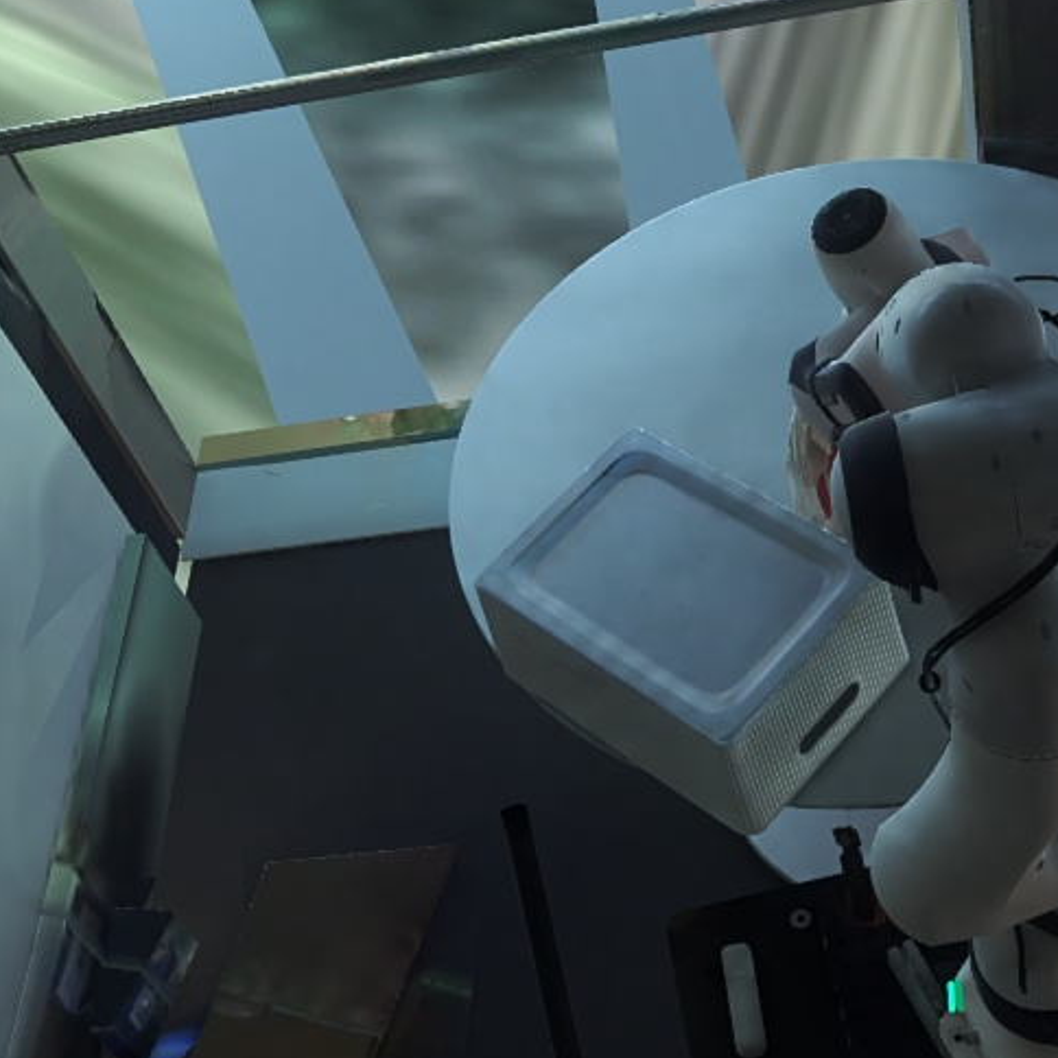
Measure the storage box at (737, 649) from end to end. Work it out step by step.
Actual size ~ 40.0 cm
Endpoints: (540, 515), (852, 728)
Apparent size = sqrt((852 - 540)**2 + (728 - 515)**2) = 378 px
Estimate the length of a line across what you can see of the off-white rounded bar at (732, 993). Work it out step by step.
Actual size ~ 10.4 cm
Endpoints: (726, 946), (742, 1055)
Apparent size = sqrt((742 - 726)**2 + (1055 - 946)**2) = 110 px
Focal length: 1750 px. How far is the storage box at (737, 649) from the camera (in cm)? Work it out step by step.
Distance from the camera = focal length * actual size / apparent size = 1750 * 40.0 / 378 = 185.2 cm
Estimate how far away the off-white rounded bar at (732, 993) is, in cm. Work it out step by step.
Distance from the camera = focal length * actual size / apparent size = 1750 * 10.4 / 110 = 165.5 cm
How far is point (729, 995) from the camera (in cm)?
165.4
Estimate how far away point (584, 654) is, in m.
1.765
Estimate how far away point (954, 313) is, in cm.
112.9
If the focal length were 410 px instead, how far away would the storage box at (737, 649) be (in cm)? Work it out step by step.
Distance from the camera = focal length * actual size / apparent size = 410 * 40.0 / 378 = 43.4 cm
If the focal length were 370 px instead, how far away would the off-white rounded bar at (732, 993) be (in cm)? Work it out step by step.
Distance from the camera = focal length * actual size / apparent size = 370 * 10.4 / 110 = 35.0 cm
